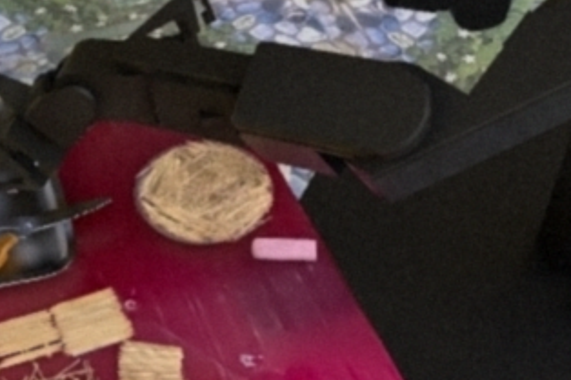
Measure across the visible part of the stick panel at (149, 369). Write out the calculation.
Actual span ≈ 6.1 cm
Opposite edges: (118, 366), (181, 373)
Span in the image = √((181 - 118)² + (373 - 366)²) = 63 px
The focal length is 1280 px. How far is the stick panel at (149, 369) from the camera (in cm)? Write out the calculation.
Distance from the camera = focal length × actual span / span in the image = 1280 × 6.1 / 63 = 123.9 cm
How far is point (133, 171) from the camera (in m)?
1.417
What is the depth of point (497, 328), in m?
1.581
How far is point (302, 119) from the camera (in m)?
1.066
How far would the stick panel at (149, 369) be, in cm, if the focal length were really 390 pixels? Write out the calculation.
Distance from the camera = focal length × actual span / span in the image = 390 × 6.1 / 63 = 37.8 cm
